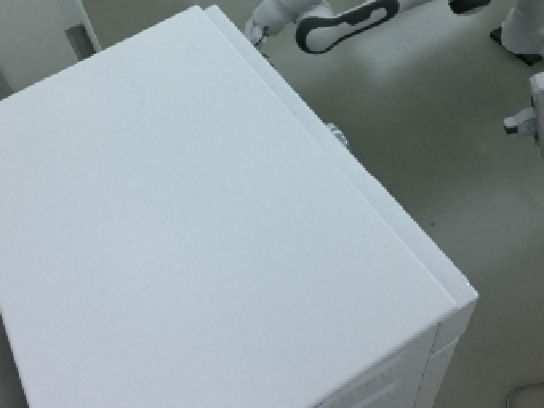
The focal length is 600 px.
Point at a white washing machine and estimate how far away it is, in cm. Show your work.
Pixel: (244, 324)
Endpoints: (22, 386), (398, 203)
Apparent size = sqrt((398 - 22)**2 + (386 - 203)**2) = 418 px
Actual size ~ 46.1 cm
Depth = focal length * actual size / apparent size = 600 * 46.1 / 418 = 66.2 cm
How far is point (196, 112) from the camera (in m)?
0.827
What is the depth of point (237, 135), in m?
0.792
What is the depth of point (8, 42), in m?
1.136
